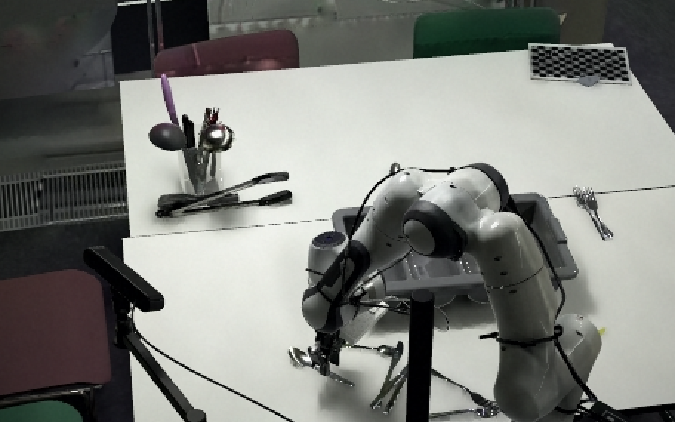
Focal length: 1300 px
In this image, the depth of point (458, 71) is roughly 3.87 m.
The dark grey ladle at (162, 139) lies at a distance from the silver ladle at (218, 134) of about 0.14 m.
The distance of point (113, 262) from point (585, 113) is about 1.95 m.
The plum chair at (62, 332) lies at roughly 3.34 m from the camera.
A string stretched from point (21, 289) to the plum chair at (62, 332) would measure 0.21 m.
